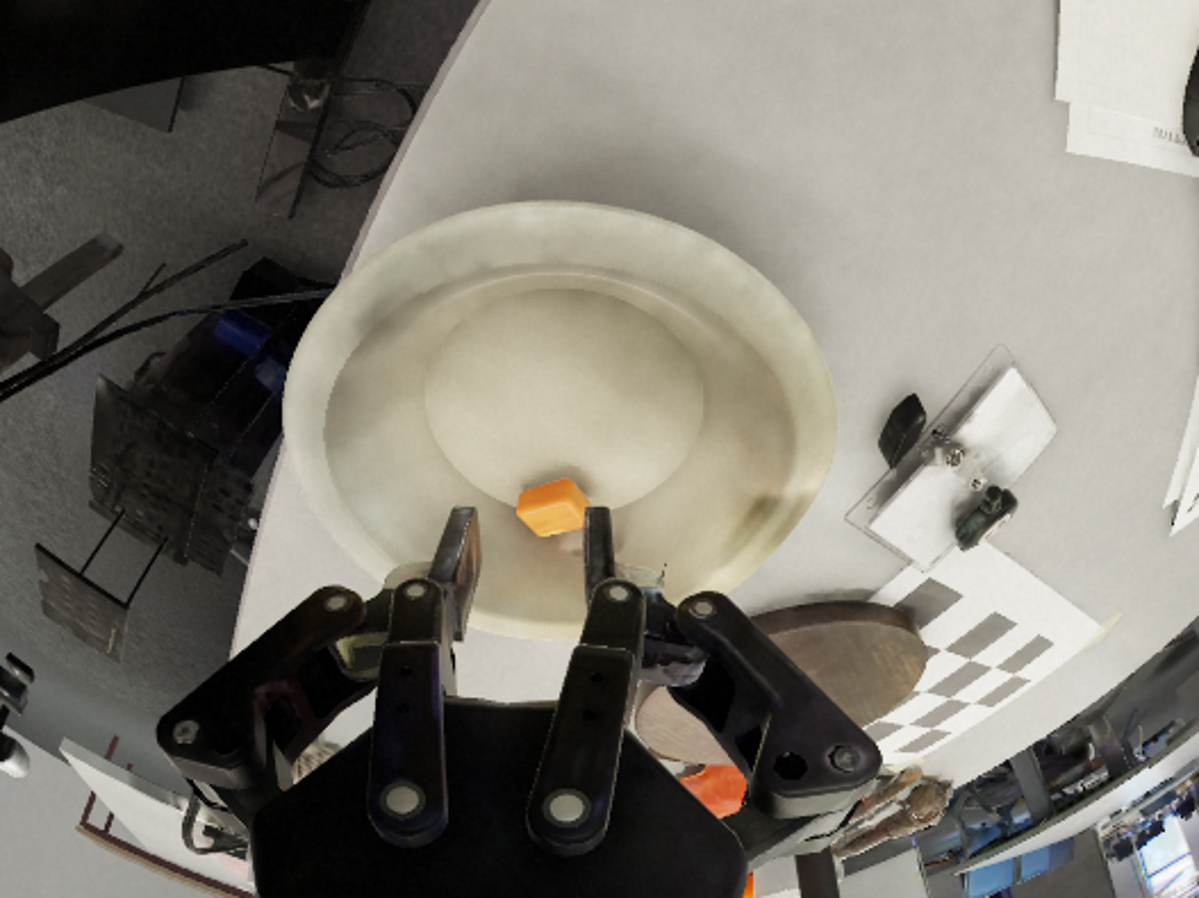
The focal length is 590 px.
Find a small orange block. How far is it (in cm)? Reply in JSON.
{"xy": [556, 508], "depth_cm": 19.5}
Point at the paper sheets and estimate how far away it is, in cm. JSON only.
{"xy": [1138, 60], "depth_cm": 10.5}
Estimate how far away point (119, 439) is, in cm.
60.8
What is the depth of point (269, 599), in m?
0.257
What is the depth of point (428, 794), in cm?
7.4
